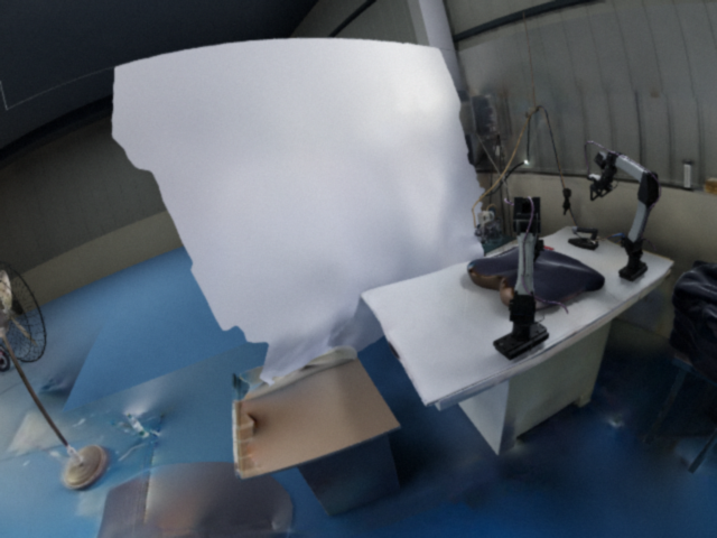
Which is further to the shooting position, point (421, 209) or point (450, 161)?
point (450, 161)

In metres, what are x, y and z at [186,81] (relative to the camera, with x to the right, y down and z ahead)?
(-0.844, -0.921, 1.242)

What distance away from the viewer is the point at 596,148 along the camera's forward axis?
5.785 feet

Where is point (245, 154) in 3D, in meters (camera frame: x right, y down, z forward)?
(-0.526, -0.536, 1.381)

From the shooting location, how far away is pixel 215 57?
1324mm

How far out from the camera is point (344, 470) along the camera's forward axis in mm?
1089

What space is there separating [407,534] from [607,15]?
3.159m

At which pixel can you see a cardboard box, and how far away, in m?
[301,424], 1.108 m

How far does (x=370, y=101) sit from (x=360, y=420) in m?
1.800

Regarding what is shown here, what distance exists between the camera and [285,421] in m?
1.130

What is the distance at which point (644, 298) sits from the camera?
1672 millimetres

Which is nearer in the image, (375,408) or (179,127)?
(375,408)

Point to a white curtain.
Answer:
[290,226]

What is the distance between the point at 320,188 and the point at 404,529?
5.339 ft

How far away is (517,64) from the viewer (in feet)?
6.679

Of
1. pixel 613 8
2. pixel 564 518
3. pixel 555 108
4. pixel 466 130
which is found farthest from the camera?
pixel 466 130

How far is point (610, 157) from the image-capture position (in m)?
1.085

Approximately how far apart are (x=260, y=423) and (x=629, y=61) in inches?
114.47

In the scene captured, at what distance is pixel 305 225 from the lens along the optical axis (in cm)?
144.6
